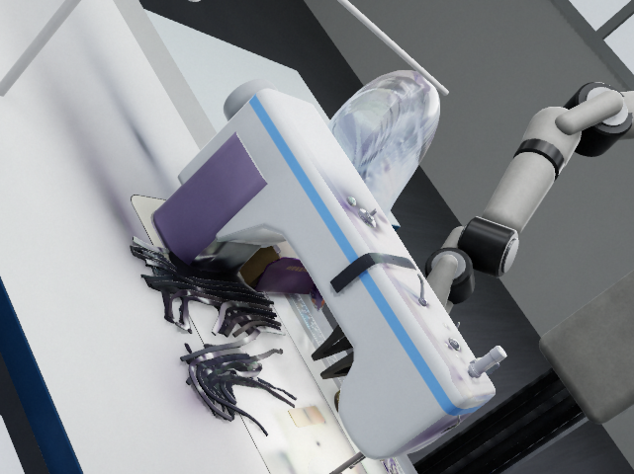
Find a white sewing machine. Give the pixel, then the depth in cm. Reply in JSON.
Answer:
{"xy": [274, 180], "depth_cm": 102.8}

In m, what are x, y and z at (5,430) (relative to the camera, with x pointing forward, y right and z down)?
(0.786, -0.272, 0.169)

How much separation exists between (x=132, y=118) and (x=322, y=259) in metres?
0.416

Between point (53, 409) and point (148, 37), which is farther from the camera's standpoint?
point (148, 37)

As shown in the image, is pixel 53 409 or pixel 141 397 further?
pixel 141 397

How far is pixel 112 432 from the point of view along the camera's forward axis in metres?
0.828

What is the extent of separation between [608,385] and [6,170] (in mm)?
974

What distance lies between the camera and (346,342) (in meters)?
1.134

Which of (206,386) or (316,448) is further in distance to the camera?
(316,448)

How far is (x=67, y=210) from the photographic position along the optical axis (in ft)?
3.280

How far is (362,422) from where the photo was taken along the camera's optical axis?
944mm

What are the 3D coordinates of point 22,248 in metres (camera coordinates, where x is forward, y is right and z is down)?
(0.903, -0.295, 0.011)

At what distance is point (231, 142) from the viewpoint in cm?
106.1

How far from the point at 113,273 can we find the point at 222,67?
921 millimetres

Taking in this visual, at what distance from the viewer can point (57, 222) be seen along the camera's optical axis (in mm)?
973

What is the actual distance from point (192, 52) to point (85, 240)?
854 mm

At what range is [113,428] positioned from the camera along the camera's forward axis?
83.2 centimetres

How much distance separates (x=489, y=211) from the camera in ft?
3.774
